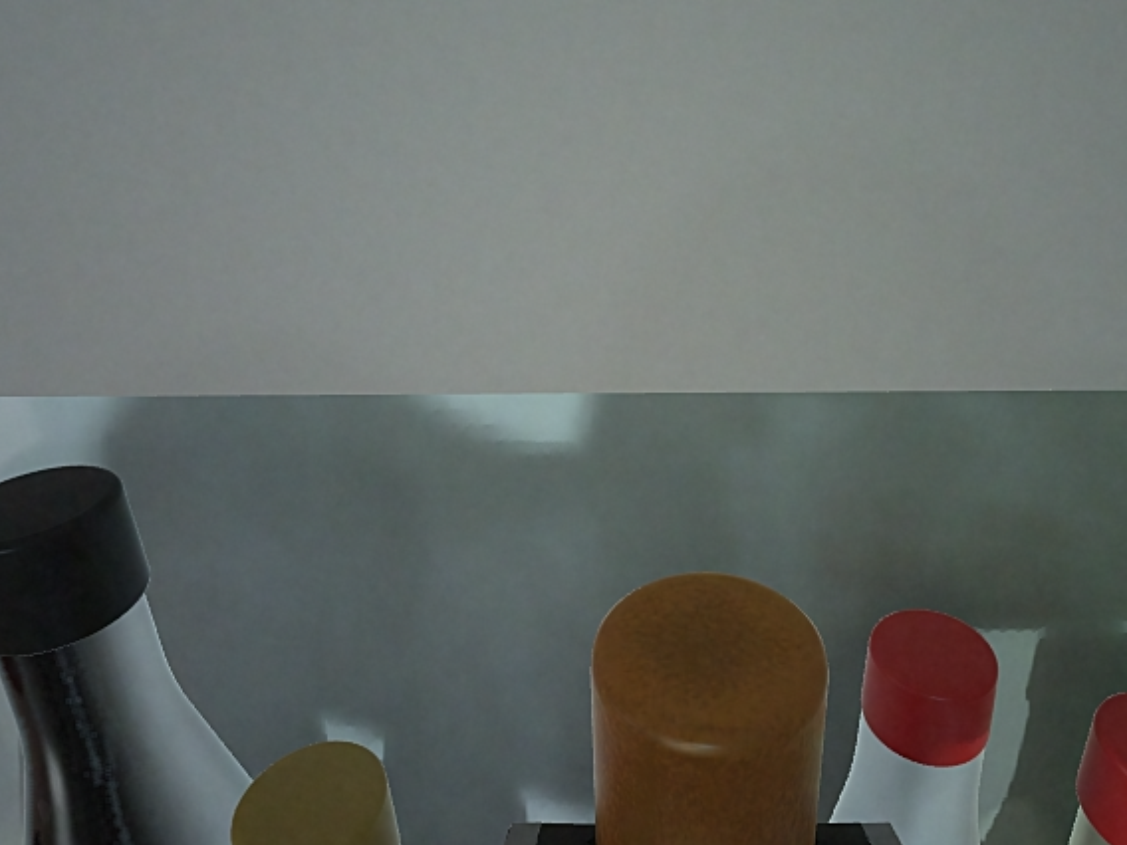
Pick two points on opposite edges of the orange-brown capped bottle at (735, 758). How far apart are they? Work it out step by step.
True size ~ 3.0 cm
Endpoints: (593, 758), (821, 758)
Apparent size = 821 - 593 = 228 px
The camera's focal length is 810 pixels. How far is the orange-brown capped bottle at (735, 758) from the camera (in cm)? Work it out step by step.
Distance = focal length * true size / apparent size = 810 * 3.0 / 228 = 10.7 cm
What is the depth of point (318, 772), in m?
0.154
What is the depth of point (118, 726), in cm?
16.1
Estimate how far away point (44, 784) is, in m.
0.159
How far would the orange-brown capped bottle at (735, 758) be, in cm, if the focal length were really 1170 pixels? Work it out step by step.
Distance = focal length * true size / apparent size = 1170 * 3.0 / 228 = 15.4 cm
